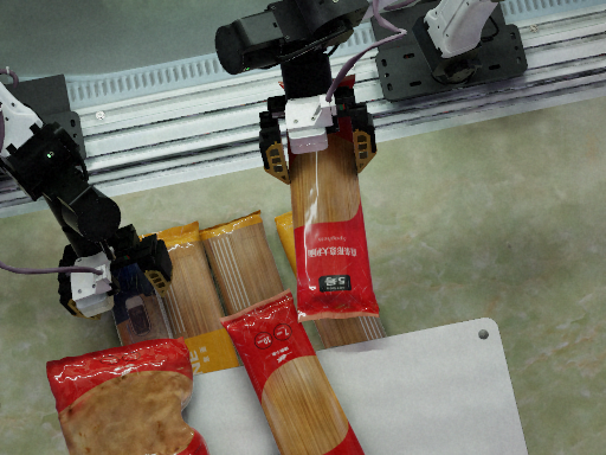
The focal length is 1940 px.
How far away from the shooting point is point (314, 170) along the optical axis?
224.8cm

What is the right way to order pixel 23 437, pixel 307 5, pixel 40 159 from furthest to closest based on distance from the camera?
pixel 23 437 → pixel 40 159 → pixel 307 5

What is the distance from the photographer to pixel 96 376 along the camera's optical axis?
2143 millimetres

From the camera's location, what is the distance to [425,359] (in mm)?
2215

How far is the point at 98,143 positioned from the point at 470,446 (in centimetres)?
72.8

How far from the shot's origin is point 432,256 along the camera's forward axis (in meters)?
2.592

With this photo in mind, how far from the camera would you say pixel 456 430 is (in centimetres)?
219.8

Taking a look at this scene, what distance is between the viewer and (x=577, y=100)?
2664 millimetres

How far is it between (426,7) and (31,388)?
2.436ft

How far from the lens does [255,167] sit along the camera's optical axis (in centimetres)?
261.5

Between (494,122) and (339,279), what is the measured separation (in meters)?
0.529

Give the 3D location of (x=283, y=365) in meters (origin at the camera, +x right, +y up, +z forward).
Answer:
(-0.022, -0.155, 2.179)

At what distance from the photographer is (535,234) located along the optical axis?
2.599m

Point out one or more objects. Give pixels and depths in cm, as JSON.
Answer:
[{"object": "red spaghetti bag", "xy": [259, 338], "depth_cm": 218.3}, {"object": "pasta bag", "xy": [245, 287], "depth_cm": 255.3}]

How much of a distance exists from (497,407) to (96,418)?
1.493 ft

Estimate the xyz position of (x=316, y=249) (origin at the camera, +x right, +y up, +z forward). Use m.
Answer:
(0.016, -0.025, 2.213)

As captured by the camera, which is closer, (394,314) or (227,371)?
(227,371)

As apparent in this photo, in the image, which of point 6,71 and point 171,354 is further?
point 6,71
